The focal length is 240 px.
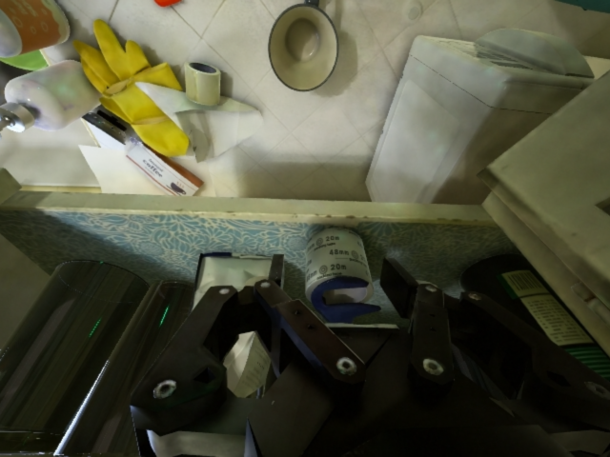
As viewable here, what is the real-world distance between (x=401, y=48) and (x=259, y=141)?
313mm

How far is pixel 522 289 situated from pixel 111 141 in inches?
28.57

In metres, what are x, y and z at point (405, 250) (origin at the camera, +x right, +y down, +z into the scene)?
(0.099, 0.022, 0.238)

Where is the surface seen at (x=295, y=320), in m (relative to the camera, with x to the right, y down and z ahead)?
(-0.003, 0.033, 0.087)

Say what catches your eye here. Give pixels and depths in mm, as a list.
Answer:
- gray mug [311, 41]: 402 mm
- yellow rubber gloves [119, 69]: 392 mm
- paper towel [228, 122]: 497 mm
- white soap dispenser [38, 91]: 337 mm
- dark blue holder [342, 290]: 214 mm

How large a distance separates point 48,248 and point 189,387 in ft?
0.86

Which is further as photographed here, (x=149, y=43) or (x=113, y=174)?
(x=113, y=174)

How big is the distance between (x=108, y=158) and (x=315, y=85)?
19.87 inches

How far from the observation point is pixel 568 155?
155 millimetres

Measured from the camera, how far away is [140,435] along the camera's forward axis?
0.211 ft

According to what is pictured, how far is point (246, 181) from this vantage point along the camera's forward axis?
23.77 inches

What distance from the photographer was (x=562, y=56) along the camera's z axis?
25.3 centimetres

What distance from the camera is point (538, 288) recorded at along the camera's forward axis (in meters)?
0.21

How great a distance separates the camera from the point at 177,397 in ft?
0.20

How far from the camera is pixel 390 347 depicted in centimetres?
8.8

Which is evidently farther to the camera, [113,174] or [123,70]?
[113,174]

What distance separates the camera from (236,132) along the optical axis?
0.51 meters

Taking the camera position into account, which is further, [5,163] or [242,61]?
[5,163]
